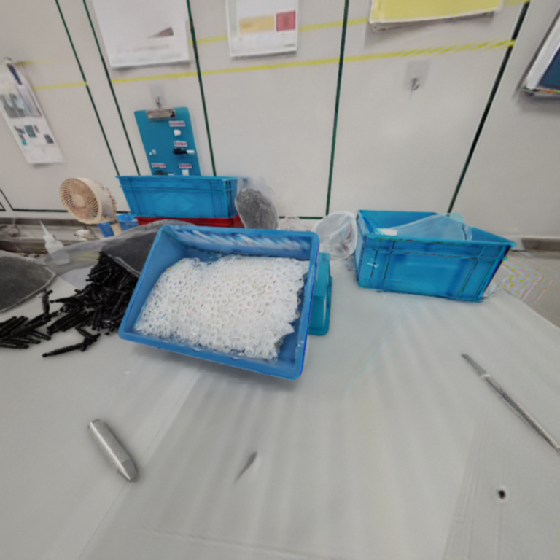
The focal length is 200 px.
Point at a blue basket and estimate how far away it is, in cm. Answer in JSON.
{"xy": [192, 245], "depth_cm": 33.8}
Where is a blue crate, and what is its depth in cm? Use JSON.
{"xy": [458, 276], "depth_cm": 36.3}
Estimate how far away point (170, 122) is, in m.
0.73
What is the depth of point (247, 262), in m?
0.30
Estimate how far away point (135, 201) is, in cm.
61.8
